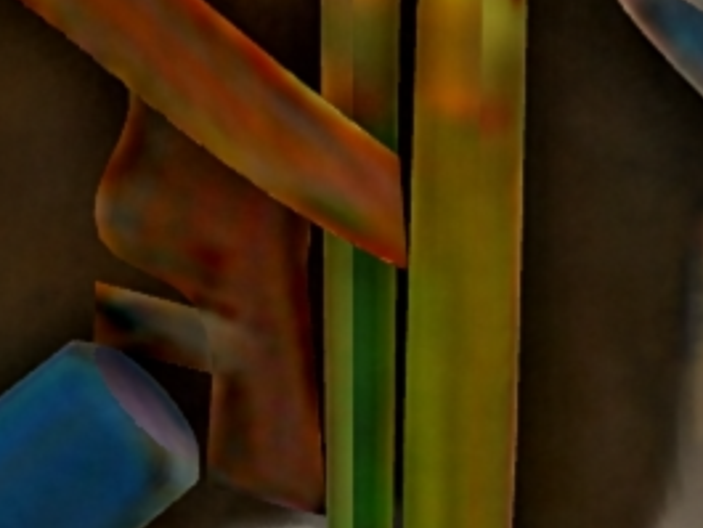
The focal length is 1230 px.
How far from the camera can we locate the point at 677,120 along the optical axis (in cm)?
9.3

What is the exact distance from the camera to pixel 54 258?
9.3 centimetres

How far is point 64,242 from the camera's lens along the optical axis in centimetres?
9.2

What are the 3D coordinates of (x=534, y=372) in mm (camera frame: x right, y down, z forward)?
(15, 9, 98)

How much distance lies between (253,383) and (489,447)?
19 millimetres

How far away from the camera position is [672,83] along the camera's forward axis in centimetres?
9.2

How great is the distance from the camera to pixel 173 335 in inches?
3.67

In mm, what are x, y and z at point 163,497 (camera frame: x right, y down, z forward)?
(-13, 17, 89)

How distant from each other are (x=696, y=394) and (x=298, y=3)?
0.045m

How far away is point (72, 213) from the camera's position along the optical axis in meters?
0.092

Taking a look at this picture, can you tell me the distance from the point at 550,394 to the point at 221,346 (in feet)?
0.088

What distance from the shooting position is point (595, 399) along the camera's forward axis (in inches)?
3.91

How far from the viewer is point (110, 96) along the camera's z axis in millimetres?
89

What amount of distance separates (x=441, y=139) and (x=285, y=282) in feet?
0.054

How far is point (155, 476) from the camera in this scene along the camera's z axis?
0.285 ft

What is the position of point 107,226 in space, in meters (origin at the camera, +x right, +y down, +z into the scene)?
(-0.017, -0.003, 0.089)

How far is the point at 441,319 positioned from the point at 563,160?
0.053 feet
